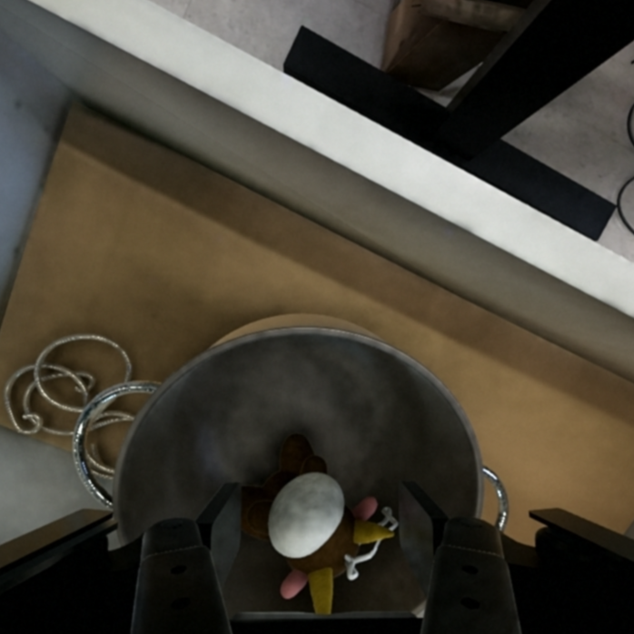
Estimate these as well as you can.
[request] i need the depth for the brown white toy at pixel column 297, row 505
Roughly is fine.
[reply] 5in
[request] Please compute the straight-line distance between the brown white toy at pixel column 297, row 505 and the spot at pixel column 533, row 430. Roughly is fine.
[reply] 5in
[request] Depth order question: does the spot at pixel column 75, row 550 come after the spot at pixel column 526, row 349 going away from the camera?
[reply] nope
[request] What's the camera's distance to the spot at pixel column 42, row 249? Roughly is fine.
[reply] 6in
